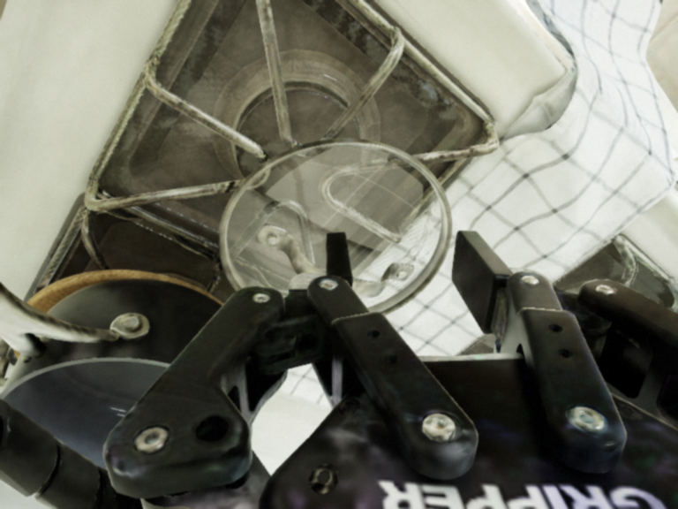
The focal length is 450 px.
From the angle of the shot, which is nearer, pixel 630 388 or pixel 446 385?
pixel 446 385

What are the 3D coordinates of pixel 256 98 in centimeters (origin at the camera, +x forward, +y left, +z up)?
(31.9, 5.8, 11.0)

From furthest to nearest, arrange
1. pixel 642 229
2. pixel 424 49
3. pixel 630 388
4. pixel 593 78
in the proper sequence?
pixel 642 229
pixel 593 78
pixel 424 49
pixel 630 388

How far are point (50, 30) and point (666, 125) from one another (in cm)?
57.9

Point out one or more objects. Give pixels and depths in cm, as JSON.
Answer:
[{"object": "grate", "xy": [249, 146], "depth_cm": 28.2}]

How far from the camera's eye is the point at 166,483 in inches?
2.92

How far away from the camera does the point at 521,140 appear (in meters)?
0.33

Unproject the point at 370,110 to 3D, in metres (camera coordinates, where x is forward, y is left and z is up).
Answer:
(0.339, -0.024, 0.108)

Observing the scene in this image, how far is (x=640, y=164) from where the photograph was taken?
35.5 centimetres

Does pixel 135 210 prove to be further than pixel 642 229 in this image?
No

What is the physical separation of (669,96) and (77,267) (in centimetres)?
162.1

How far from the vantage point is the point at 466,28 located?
0.29m

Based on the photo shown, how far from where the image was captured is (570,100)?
316mm

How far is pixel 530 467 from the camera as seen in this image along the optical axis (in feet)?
0.25

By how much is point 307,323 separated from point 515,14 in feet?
0.85

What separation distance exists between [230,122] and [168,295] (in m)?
0.13

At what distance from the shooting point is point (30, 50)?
0.26 metres

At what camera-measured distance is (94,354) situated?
0.26m
